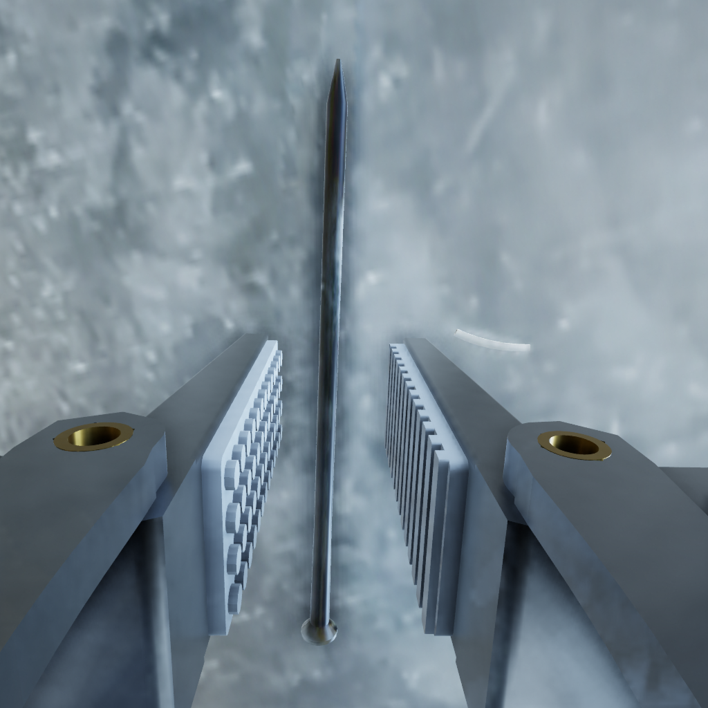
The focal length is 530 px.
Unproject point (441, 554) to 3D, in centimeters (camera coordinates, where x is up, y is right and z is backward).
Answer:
(-2.2, 0.9, -5.7)

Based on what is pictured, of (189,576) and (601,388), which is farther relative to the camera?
(601,388)

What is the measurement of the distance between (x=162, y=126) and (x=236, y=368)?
0.06 meters

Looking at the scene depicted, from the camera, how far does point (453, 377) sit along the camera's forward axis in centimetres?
8.0

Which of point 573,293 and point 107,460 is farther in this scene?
point 573,293

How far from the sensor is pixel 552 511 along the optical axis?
1.43 inches

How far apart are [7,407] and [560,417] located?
5.03 inches

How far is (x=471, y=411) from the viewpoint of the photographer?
0.07m

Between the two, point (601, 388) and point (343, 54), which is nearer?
point (343, 54)

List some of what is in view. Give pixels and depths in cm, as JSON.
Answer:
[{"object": "dark steel nail", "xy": [321, 635], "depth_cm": 12.9}]

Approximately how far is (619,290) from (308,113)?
7.8 cm

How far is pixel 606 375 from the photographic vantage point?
0.12 metres

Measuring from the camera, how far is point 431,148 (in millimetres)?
110

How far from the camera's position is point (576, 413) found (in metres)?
0.13

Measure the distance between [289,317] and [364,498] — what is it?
0.158 ft

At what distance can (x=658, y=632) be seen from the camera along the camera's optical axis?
0.03 meters

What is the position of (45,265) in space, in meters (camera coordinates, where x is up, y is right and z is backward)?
(0.019, -0.066, -0.113)

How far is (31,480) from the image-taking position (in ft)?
0.12
